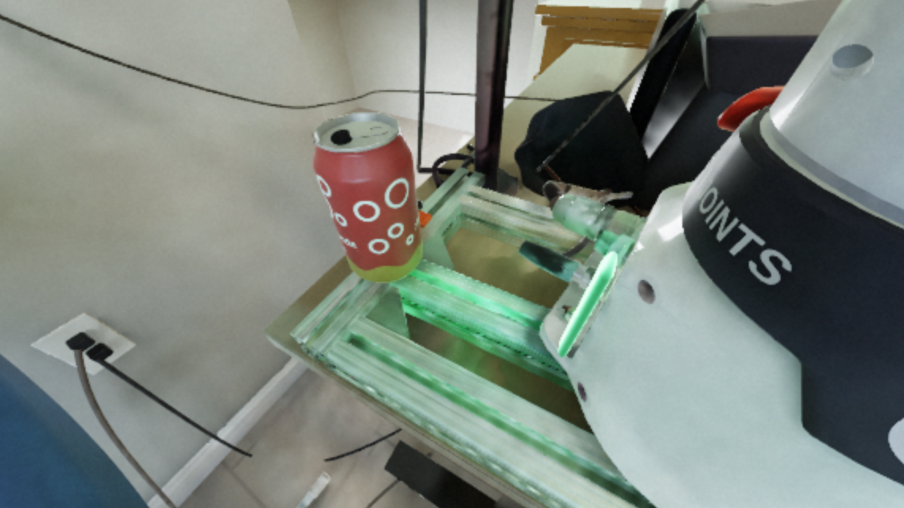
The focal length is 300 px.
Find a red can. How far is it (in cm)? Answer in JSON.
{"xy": [352, 185], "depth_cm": 17.5}
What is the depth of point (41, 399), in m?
0.170
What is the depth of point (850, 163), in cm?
6.4
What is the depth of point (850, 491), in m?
0.084
